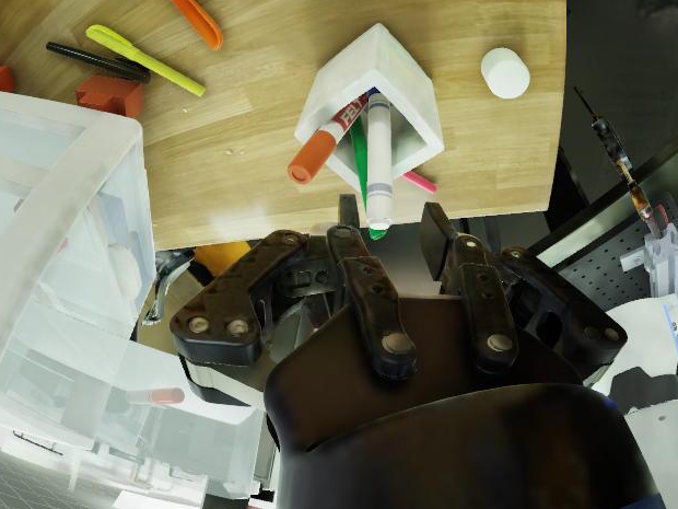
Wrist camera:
The distance from the camera to the white pen holder at (370, 55) is 18.6 centimeters.
Looking through the camera, the orange-red block at (94, 96) is about 25.0 centimeters away.
The z-distance from the camera to point (222, 114) is 30.8 centimeters.
The picture puts the black marker at (114, 67) at a depth of 25.3 centimeters.
Out of point (610, 74) and point (598, 312), the one further from the camera is point (610, 74).
The camera depth at point (423, 93) is 22.0 centimeters.
The distance from the camera to point (582, 473) is 3.0 centimeters.
From the look of it, point (489, 94) is 26.0 centimeters from the camera.
